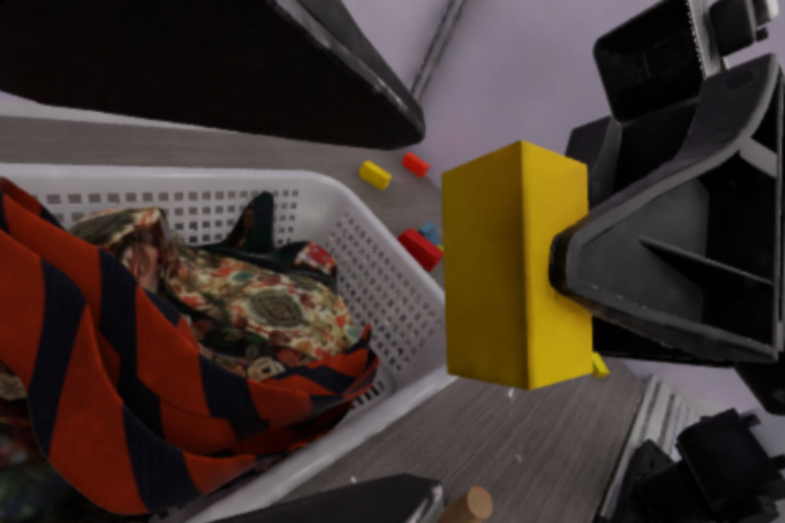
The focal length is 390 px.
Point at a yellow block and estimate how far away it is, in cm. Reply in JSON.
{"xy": [500, 329], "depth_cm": 8.2}
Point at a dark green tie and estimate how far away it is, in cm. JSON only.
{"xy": [250, 237], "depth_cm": 37.0}
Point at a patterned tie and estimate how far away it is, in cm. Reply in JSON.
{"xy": [305, 251], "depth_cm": 38.1}
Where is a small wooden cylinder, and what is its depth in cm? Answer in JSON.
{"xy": [465, 515], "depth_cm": 30.0}
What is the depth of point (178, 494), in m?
0.172
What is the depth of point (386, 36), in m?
0.695
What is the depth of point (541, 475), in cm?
41.9
